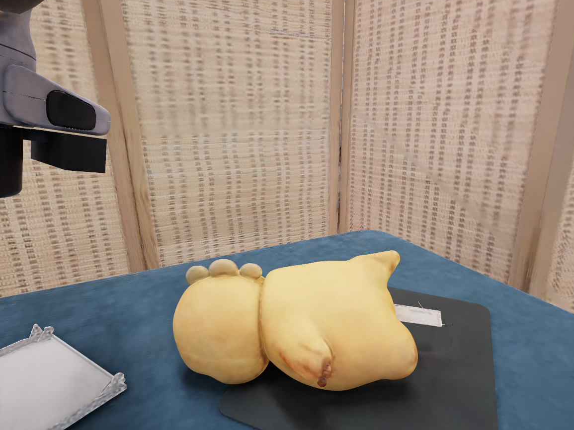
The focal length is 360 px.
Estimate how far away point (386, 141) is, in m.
0.83
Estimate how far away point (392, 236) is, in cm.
68.1
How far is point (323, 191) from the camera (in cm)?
96.8
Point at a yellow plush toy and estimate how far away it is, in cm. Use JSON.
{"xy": [342, 318], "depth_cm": 26.9}
